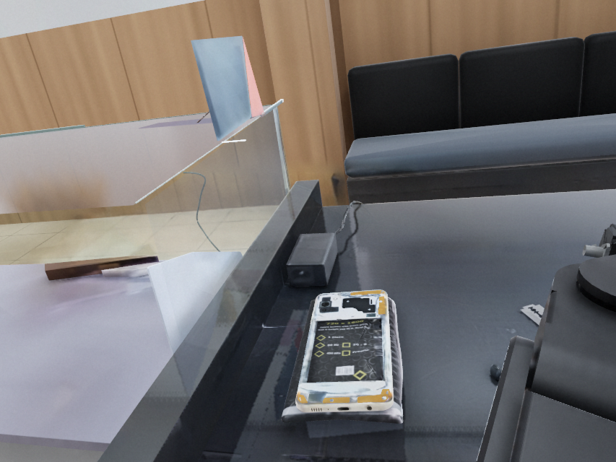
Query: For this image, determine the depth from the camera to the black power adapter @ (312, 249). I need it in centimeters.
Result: 61.3 centimeters
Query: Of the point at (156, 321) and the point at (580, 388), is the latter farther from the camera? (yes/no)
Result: No
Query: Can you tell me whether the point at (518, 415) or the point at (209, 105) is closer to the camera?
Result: The point at (518, 415)
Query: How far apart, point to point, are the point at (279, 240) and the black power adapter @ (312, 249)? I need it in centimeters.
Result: 4.4 centimeters
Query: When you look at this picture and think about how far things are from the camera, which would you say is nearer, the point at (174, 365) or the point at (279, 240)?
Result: The point at (174, 365)
